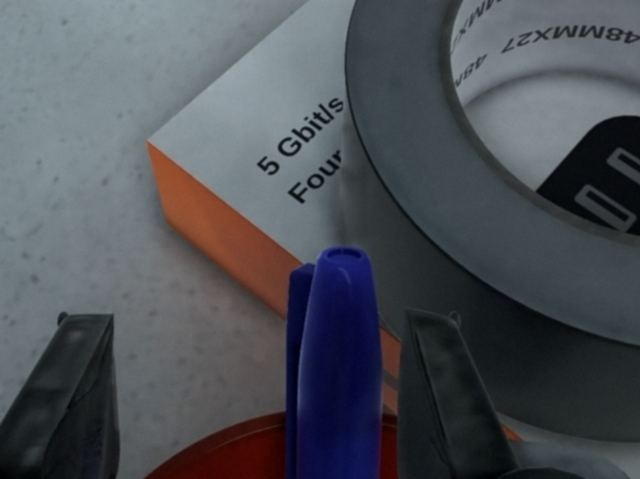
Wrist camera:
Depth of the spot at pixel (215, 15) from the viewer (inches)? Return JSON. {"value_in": 12.0}
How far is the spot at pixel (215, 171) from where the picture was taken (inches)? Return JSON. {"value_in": 8.9}
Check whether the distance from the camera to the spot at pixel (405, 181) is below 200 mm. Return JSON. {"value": true}
